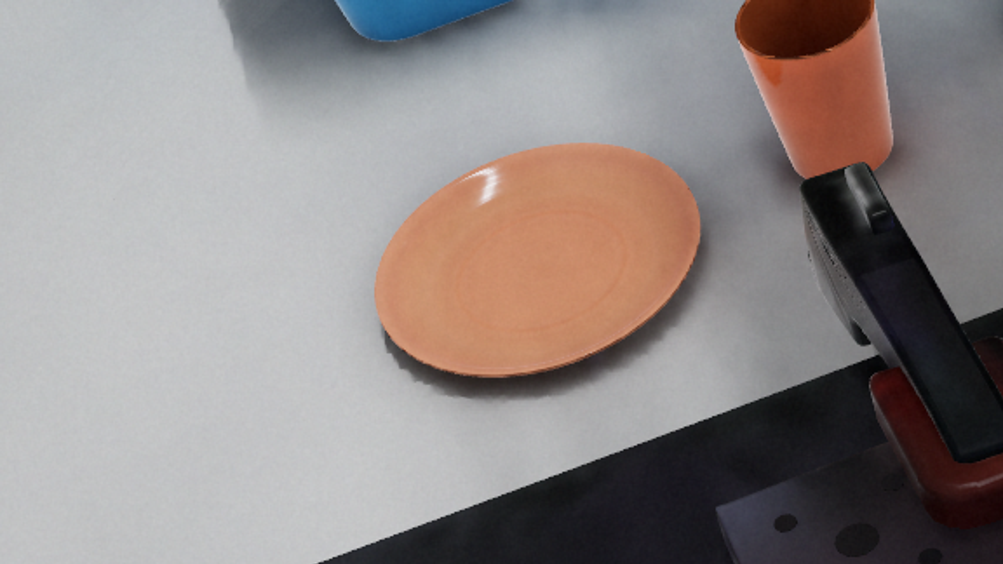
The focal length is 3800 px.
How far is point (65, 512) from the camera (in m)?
1.10
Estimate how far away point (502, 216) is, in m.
1.14
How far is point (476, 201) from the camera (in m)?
1.15
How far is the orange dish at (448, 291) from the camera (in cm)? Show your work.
True span: about 9.9 cm
Edge pixels: (378, 313), (697, 206)
Apparent span = sqrt((697 - 378)^2 + (313 - 206)^2) = 336 px
Distance from the camera = focal length * true span / apparent span = 3800 * 9.9 / 336 = 112.0 cm
